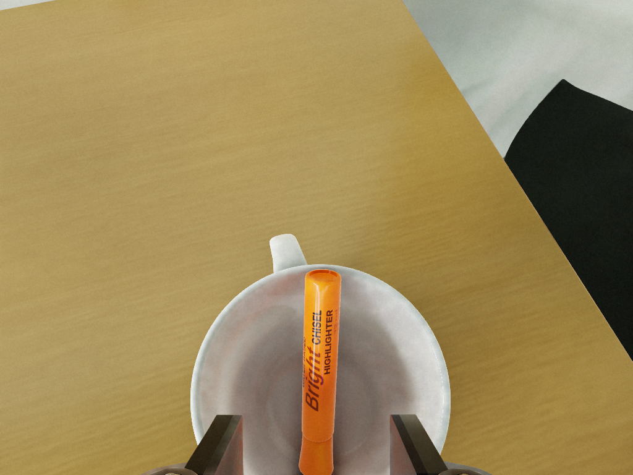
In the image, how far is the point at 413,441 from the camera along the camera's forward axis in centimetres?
11.2

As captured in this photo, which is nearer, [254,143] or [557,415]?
[557,415]

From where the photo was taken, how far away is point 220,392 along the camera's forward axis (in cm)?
23.0

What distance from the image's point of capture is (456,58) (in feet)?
2.426

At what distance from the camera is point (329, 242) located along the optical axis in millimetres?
340

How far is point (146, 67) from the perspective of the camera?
42.5 cm

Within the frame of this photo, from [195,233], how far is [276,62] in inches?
7.65

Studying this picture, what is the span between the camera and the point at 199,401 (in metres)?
0.201

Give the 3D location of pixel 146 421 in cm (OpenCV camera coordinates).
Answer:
(-10.7, 11.6, 28.1)

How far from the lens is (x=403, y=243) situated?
0.340m

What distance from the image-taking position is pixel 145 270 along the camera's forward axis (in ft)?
1.078

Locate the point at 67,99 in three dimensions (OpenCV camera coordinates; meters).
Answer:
(-0.225, -0.125, 0.405)

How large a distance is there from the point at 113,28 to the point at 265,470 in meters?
0.433

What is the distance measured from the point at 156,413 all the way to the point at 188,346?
0.045m

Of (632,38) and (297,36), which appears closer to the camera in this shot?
(297,36)

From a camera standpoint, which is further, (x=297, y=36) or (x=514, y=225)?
(x=297, y=36)

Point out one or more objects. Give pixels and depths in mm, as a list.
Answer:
- orange highlighter (318, 400): 231 mm

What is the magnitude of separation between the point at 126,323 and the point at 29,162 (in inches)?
6.86
